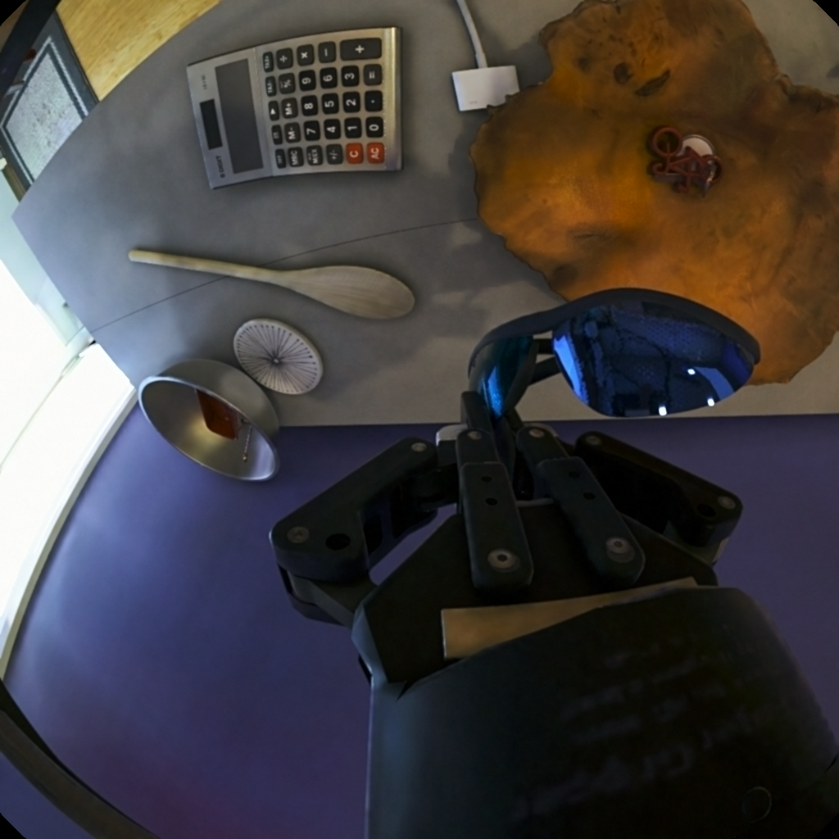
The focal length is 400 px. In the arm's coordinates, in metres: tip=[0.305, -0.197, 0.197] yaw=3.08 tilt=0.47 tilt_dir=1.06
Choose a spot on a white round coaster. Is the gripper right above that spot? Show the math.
White round coaster: at (281, 345)
Spot straight below the gripper: (497, 247)
Gap right in the image ≈ -0.200 m
Gap up in the image ≈ -0.117 m
Image right, in the arm's axes = (cos(yaw), sin(yaw)) = (cos(3.08), sin(3.08)) = (-0.998, 0.062)
Image up, in the arm's axes = (-sin(yaw), cos(yaw)) = (-0.062, -0.998)
Move = gap right × image right + gap up × image up = -0.200 × (-0.998, 0.062) + (-0.117) × (-0.062, -0.998) = (0.207, 0.104) m
Goal = tip + move = (0.305, -0.197) + (0.207, 0.104) = (0.512, -0.093) m
Distance to move = √(0.207² + 0.104²) = 0.232 m
Lined up (within 0.02 m)? 0.232 ≥ 0.02, so no
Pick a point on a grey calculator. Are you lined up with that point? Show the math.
Grey calculator: at (335, 116)
Spot straight below the gripper: (497, 247)
Gap right in the image ≈ -0.108 m
Gap up in the image ≈ 0.099 m
Image right, in the arm's axes = (cos(yaw), sin(yaw)) = (cos(3.08), sin(3.08)) = (-0.998, 0.062)
Image up, in the arm's axes = (-sin(yaw), cos(yaw)) = (-0.062, -0.998)
Move = gap right × image right + gap up × image up = -0.108 × (-0.998, 0.062) + 0.099 × (-0.062, -0.998) = (0.102, -0.105) m
Goal = tip + move = (0.305, -0.197) + (0.102, -0.105) = (0.407, -0.302) m
Distance to move = √(0.102² + (-0.105)²) = 0.146 m
Lined up (within 0.02 m)? 0.146 ≥ 0.02, so no
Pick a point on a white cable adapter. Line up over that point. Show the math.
White cable adapter: at (487, 81)
Spot straight below the gripper: (497, 247)
Gap right in the image ≈ -0.014 m
Gap up in the image ≈ 0.121 m
Image right, in the arm's axes = (cos(yaw), sin(yaw)) = (cos(3.08), sin(3.08)) = (-0.998, 0.062)
Image up, in the arm's axes = (-sin(yaw), cos(yaw)) = (-0.062, -0.998)
Move = gap right × image right + gap up × image up = -0.014 × (-0.998, 0.062) + 0.121 × (-0.062, -0.998) = (0.006, -0.122) m
Goal = tip + move = (0.305, -0.197) + (0.006, -0.122) = (0.311, -0.319) m
Distance to move = √(0.006² + (-0.122)²) = 0.122 m
Lined up before the move (within 0.02 m)? 0.122 ≥ 0.02, so no
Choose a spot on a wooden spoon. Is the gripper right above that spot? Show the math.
Wooden spoon: at (336, 283)
Spot straight below the gripper: (497, 247)
Gap right in the image ≈ -0.129 m
Gap up in the image ≈ -0.041 m
Image right, in the arm's axes = (cos(yaw), sin(yaw)) = (cos(3.08), sin(3.08)) = (-0.998, 0.062)
Image up, in the arm's axes = (-sin(yaw), cos(yaw)) = (-0.062, -0.998)
Move = gap right × image right + gap up × image up = -0.129 × (-0.998, 0.062) + (-0.041) × (-0.062, -0.998) = (0.131, 0.033) m
Goal = tip + move = (0.305, -0.197) + (0.131, 0.033) = (0.436, -0.164) m
Distance to move = √(0.131² + 0.033²) = 0.135 m
Lined up (within 0.02 m)? 0.135 ≥ 0.02, so no
